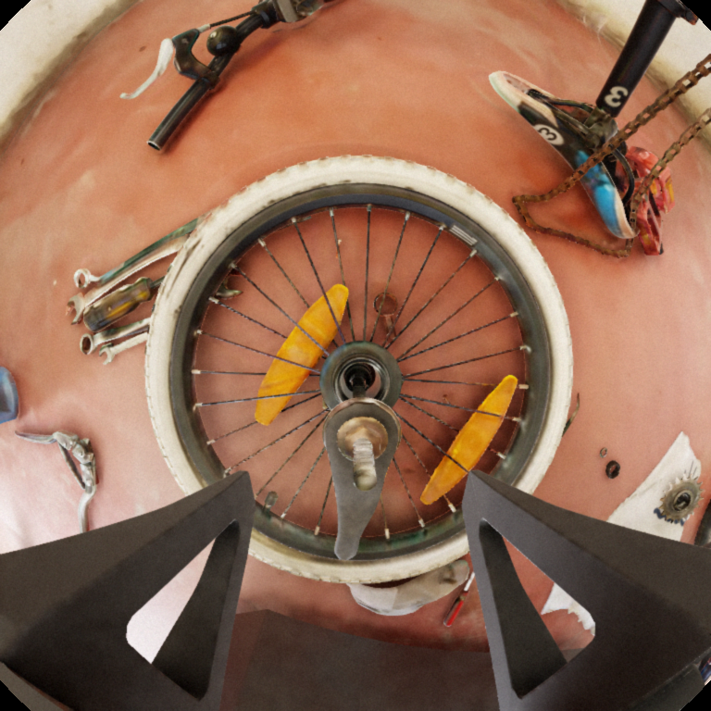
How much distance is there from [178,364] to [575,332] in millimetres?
380

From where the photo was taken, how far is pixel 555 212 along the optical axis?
0.29m

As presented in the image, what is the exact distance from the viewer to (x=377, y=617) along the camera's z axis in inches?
11.83

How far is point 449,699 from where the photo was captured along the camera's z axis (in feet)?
0.62

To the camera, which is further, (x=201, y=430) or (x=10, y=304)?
(x=10, y=304)

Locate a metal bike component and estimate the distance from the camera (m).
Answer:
(356,465), 0.133 m

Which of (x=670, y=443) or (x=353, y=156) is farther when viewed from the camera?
(x=670, y=443)

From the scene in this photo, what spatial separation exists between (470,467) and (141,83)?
624 mm

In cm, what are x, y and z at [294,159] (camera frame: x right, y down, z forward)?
(-6.1, -19.6, 28.9)

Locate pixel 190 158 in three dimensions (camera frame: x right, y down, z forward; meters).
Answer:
(-0.182, -0.216, 0.289)

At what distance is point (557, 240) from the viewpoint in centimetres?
29.1

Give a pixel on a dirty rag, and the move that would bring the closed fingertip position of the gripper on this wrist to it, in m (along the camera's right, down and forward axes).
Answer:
(423, 584), offset (0.067, 0.190, 0.184)

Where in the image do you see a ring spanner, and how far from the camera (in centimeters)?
(80, 285), 27.0 centimeters

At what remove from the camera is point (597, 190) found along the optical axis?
0.25 metres

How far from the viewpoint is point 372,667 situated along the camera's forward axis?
22.2 cm

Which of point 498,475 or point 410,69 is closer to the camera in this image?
point 498,475

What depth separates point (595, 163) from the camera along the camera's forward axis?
222mm

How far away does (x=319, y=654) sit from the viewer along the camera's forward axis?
224 mm

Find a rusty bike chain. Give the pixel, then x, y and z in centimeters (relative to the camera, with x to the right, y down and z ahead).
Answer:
[590, 161], at (22.5, -18.6, 22.4)

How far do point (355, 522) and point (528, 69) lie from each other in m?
0.55

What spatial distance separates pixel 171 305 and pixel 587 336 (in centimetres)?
40.1
